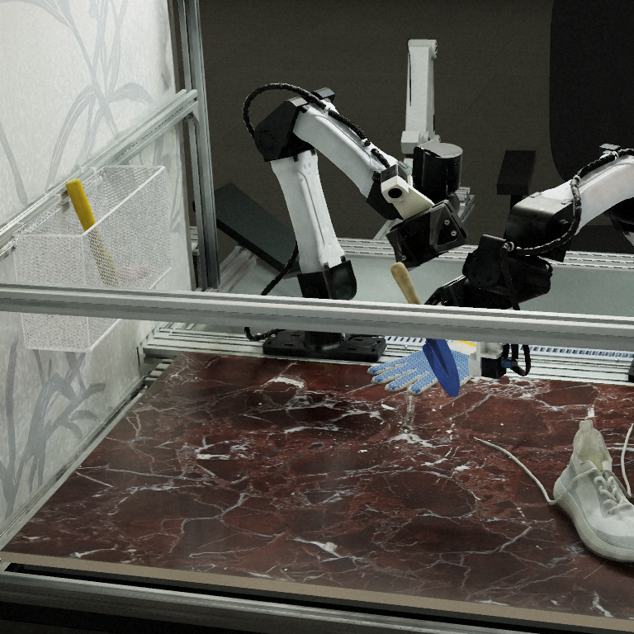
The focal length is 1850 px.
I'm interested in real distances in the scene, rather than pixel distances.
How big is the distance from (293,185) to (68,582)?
83.4cm

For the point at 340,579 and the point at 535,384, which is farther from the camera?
the point at 535,384

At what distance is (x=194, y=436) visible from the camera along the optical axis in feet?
9.235

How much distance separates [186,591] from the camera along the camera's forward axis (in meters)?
2.540

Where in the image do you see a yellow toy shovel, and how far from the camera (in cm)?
[79, 197], 274.8 cm

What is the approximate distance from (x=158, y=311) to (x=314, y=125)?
0.728 m

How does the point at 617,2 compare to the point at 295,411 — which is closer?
the point at 295,411

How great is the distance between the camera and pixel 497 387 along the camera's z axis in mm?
2934

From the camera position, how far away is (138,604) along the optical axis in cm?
241.2

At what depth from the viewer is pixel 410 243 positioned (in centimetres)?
274.7

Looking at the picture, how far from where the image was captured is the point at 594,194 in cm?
256.2

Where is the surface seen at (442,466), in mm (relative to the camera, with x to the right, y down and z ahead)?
(182, 216, 2685)

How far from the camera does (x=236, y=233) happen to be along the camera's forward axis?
3.620 m

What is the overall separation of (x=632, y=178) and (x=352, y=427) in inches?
22.55

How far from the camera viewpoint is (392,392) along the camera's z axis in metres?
2.934

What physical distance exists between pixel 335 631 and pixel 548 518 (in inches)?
14.15

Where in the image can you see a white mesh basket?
(155, 281)

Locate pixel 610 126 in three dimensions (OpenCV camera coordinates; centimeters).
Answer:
(69.6, -45.1, 438.4)
